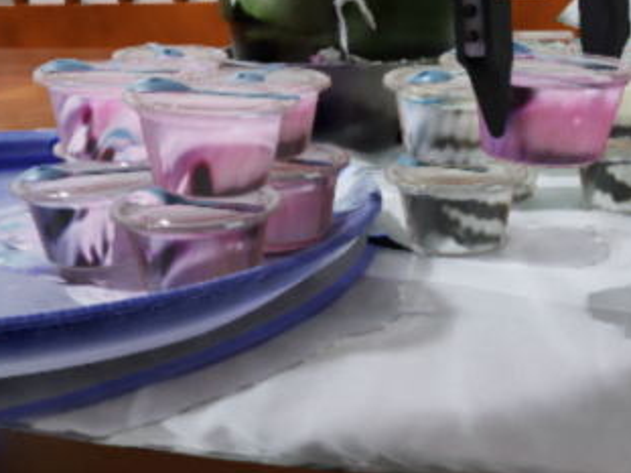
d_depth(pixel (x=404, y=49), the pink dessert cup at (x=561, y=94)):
11.5 inches
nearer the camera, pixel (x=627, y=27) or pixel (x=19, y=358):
pixel (x=19, y=358)
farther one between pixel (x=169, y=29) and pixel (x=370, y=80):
pixel (x=169, y=29)
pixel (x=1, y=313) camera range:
16.6 inches
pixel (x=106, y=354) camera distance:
14.6 inches
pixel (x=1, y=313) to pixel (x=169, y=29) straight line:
50.0 inches
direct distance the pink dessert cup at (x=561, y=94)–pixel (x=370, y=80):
11.7 inches
